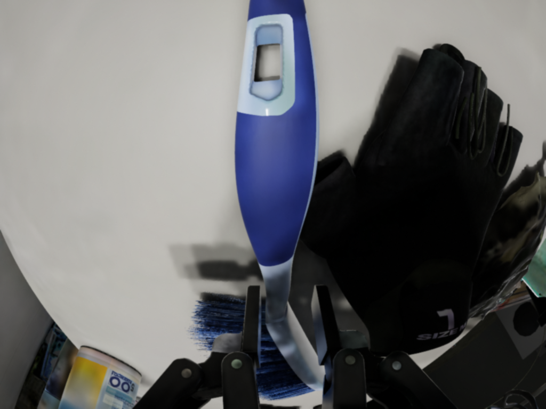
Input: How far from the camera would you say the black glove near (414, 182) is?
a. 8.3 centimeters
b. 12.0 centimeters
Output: a.
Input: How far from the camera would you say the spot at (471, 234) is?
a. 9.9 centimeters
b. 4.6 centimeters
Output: a.
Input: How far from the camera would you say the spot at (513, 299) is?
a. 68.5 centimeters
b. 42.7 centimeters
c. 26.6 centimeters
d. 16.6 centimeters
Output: b.
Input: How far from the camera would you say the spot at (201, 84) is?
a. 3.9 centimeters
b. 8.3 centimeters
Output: b.
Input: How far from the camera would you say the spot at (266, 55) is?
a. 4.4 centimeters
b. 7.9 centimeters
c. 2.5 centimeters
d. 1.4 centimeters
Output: b.
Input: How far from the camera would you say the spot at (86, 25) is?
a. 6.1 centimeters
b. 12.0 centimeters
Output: a.
